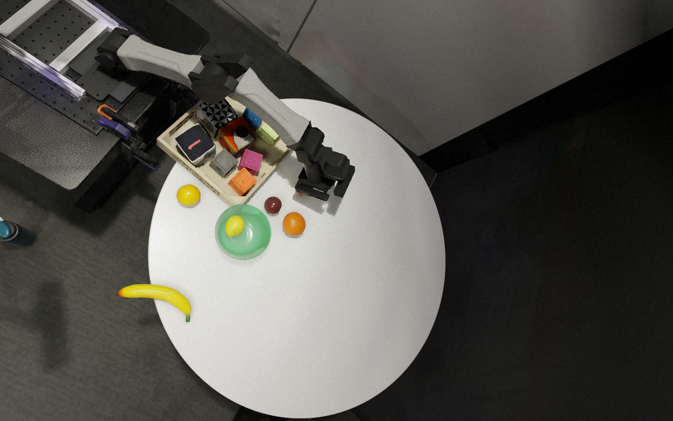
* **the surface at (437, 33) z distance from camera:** 1576 mm
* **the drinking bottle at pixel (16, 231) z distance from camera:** 1277 mm
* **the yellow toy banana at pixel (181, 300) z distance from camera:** 955 mm
